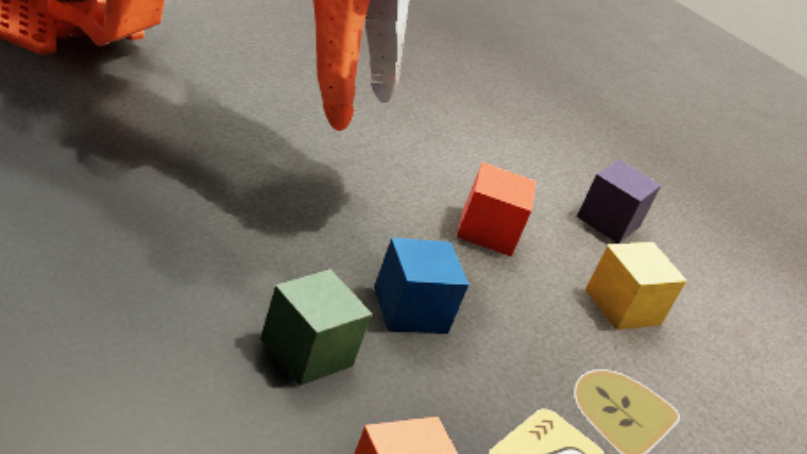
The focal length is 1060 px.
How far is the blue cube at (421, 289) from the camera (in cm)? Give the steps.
Physical size ≈ 4.1 cm
Edge pixels: (419, 333), (424, 240)
Size in the image = sqrt((424 - 419)^2 + (333 - 240)^2) = 93 px
Distance from the camera = focal length * physical size / size in the image = 1060 * 4.1 / 93 = 46.7 cm
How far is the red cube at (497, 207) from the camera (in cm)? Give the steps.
Physical size ≈ 4.0 cm
Edge pixels: (484, 247), (510, 173)
Size in the image = sqrt((510 - 484)^2 + (247 - 173)^2) = 78 px
Distance from the camera = focal length * physical size / size in the image = 1060 * 4.0 / 78 = 54.4 cm
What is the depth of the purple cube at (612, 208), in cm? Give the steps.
Physical size ≈ 4.0 cm
Edge pixels: (599, 231), (637, 169)
Size in the image = sqrt((637 - 599)^2 + (231 - 169)^2) = 73 px
Distance from the camera = focal length * physical size / size in the image = 1060 * 4.0 / 73 = 58.1 cm
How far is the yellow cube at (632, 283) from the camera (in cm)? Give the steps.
Physical size ≈ 4.6 cm
Edge pixels: (604, 252), (664, 319)
Size in the image = sqrt((664 - 604)^2 + (319 - 252)^2) = 90 px
Distance from the camera = focal length * physical size / size in the image = 1060 * 4.6 / 90 = 54.2 cm
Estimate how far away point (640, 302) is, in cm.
50.3
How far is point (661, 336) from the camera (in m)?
0.516
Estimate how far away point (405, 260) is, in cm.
45.4
